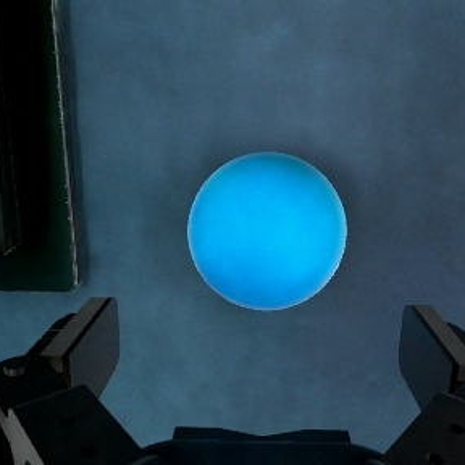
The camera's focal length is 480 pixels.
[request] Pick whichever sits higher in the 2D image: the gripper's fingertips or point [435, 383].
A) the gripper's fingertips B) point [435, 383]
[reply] A)
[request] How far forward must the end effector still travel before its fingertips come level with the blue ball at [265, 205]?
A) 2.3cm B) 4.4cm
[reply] A)
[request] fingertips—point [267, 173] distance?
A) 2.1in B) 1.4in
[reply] A)
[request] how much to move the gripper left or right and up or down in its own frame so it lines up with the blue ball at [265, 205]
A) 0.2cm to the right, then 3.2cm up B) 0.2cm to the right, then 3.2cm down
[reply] A)
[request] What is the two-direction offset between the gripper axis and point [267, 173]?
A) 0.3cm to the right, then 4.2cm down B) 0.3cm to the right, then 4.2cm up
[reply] B)
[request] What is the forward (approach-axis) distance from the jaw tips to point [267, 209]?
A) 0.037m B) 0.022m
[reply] B)
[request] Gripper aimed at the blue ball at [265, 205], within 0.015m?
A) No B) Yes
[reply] A)
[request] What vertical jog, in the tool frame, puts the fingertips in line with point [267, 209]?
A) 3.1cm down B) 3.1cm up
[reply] B)
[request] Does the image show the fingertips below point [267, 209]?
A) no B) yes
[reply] B)
